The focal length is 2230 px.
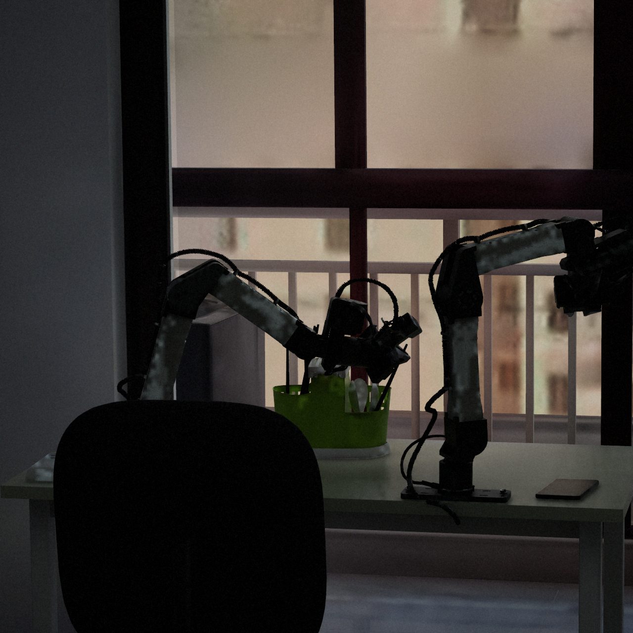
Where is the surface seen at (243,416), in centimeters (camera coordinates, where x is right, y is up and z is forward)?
(-10.8, -14.9, 331.2)

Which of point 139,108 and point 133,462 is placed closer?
point 133,462

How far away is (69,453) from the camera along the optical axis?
337.3cm

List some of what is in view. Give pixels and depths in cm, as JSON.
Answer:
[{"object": "black phone", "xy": [577, 489], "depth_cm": 417.4}]

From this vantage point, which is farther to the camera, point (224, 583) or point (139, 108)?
point (139, 108)

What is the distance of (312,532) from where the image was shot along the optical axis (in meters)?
3.346

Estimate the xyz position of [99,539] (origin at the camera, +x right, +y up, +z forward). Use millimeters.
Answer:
(-331, -339, 3397)

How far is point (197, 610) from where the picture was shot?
3.377m

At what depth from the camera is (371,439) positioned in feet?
14.917

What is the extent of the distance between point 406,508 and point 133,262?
3.846 feet

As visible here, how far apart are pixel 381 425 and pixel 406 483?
28.7 centimetres

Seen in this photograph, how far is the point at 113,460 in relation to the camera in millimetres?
3356

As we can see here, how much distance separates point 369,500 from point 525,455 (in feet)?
1.731

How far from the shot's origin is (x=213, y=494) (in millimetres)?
3343

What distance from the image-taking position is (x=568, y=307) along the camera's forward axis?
423.7 cm

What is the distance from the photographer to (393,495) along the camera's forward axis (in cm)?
418.7

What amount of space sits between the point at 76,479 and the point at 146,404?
164 millimetres

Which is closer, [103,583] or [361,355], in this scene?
[103,583]
